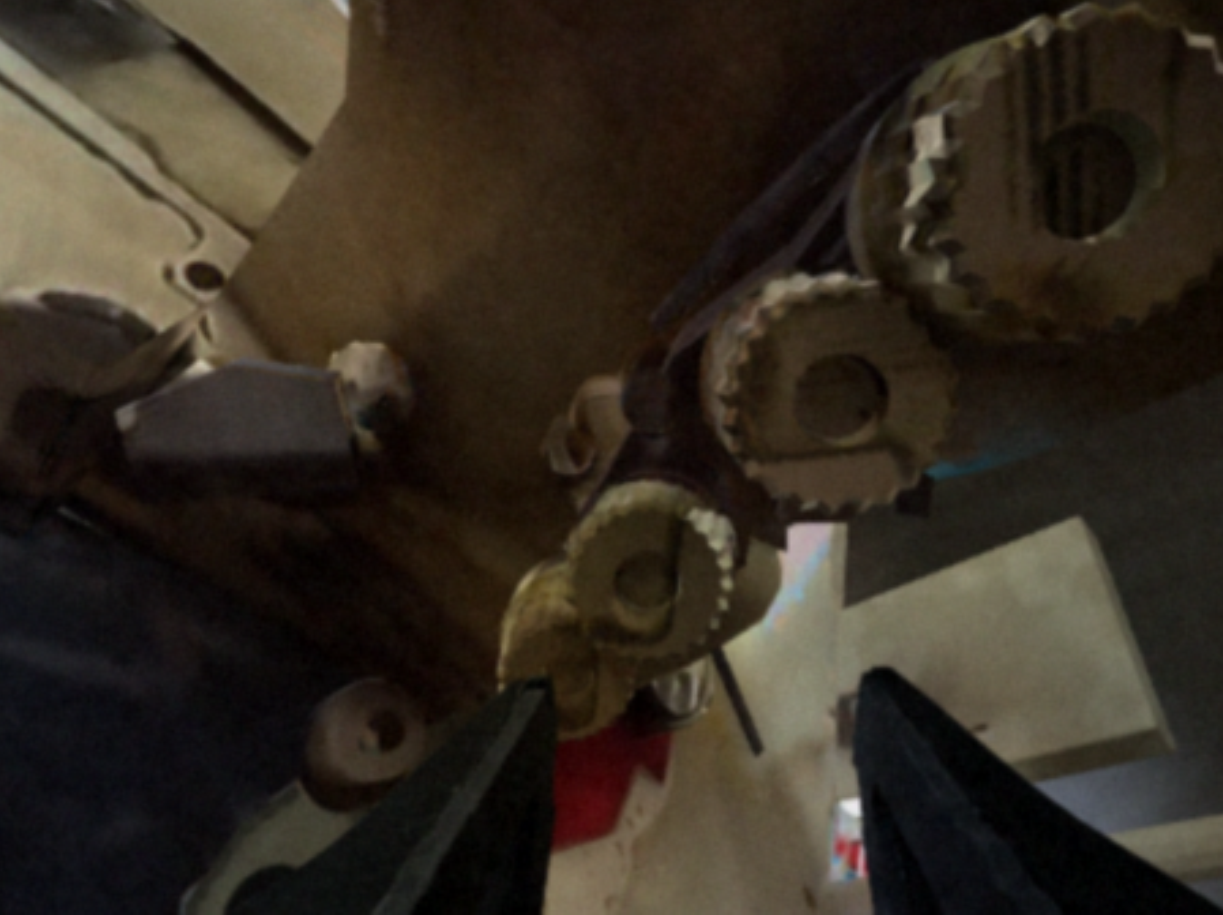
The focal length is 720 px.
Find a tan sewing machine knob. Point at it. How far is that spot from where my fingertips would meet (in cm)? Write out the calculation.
Where the fingertips would meet: pixel (704, 712), depth ≈ 9.5 cm
Tan sewing machine knob: pixel (649, 537), depth ≈ 10.7 cm
Forward = object depth − fingertip depth = 10.7 − 9.5 = 1.2 cm
Right of the fingertips ≈ -0.8 cm
Down from the fingertips ≈ -2.1 cm
Distance = √(forward² + right² + down²) = √(1.2² + (-0.8)² + (-2.1)²) = 2.5 cm
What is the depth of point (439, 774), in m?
0.068
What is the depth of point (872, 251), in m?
0.074
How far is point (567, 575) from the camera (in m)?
0.107
